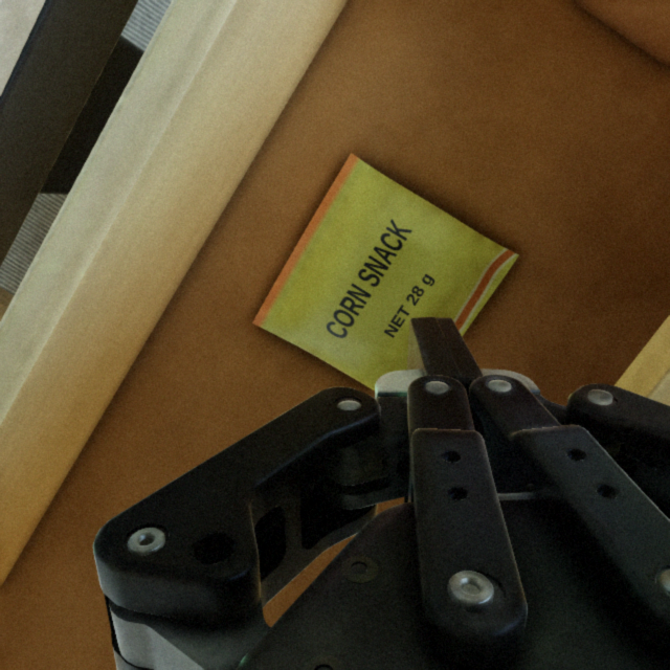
> Which one is more distant from the lens: the point at column 247, row 637 or the snack packet @ column 321, row 291?
the snack packet @ column 321, row 291
> What is the depth value of the point at column 525, row 446? Round it.
around 10 centimetres
> So how far away from us is the point at column 160, row 38 in this picture? Round it.
around 22 centimetres
